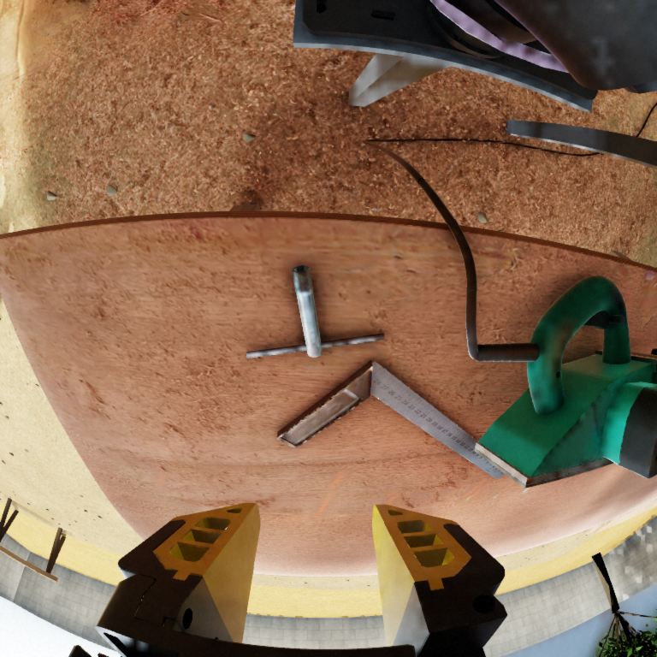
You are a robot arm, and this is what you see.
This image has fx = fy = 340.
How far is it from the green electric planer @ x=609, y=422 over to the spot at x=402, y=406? 7 inches.
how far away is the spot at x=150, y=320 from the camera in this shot 10 inches.
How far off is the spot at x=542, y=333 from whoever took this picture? 8 inches.
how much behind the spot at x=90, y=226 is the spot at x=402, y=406 4 inches.
